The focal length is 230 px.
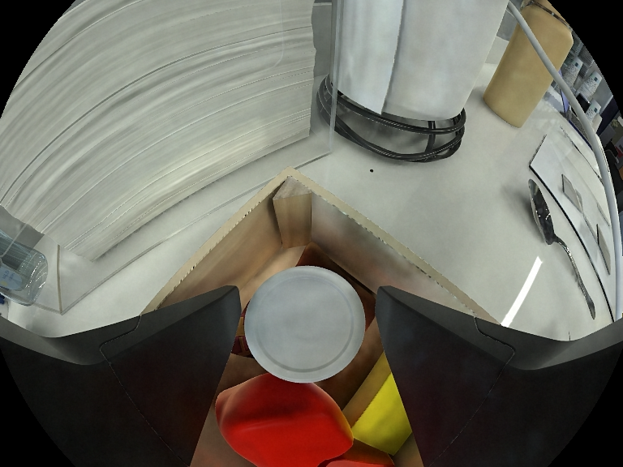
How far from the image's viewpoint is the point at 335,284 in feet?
0.251

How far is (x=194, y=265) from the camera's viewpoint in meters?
0.079

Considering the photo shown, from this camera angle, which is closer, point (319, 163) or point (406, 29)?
point (406, 29)

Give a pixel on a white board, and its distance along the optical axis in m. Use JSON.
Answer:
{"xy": [551, 176], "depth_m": 0.192}

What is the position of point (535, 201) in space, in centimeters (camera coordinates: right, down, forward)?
(24.7, -3.5, 16.4)

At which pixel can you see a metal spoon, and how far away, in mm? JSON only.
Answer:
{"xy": [547, 228], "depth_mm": 158}

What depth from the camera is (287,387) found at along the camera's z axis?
74mm

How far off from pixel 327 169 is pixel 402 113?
0.076 metres

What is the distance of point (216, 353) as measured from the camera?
5.0cm

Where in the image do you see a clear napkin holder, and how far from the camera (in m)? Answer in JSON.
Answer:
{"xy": [281, 98], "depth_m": 0.119}

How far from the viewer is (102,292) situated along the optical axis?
0.421 feet

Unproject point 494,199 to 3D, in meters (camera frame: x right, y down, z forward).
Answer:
(0.179, -0.034, 0.172)

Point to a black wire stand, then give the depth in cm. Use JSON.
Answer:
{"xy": [424, 156], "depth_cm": 16.9}

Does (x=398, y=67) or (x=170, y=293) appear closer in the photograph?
(x=170, y=293)

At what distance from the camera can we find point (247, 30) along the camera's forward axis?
87mm

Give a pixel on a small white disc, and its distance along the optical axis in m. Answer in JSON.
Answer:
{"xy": [314, 314], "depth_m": 0.073}

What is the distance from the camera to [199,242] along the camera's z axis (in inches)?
5.89

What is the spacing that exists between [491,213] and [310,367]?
0.667ft

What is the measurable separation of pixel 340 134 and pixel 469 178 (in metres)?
0.133

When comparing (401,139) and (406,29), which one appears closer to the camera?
(406,29)

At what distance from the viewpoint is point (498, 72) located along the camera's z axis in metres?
0.206

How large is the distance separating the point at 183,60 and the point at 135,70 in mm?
26
